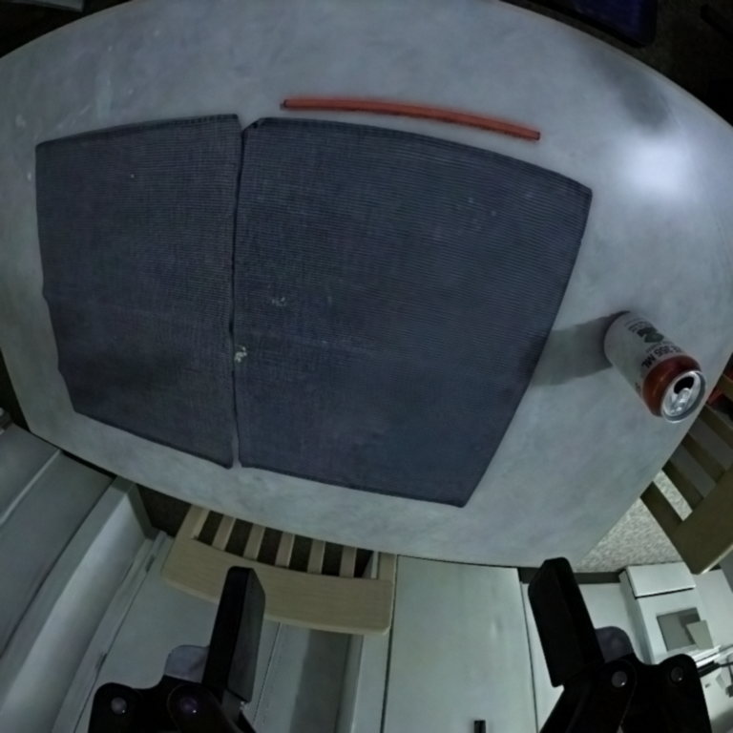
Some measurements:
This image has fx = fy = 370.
| hand lateral shift for the soda can (centimeters; count right as positive) | 23.8 |
| hand lateral shift for the red straw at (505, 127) (centimeters; count right as positive) | 10.9 |
| hand lateral shift for the dark blue cloth at (436, 253) (centimeters; positive means right) | 5.4 |
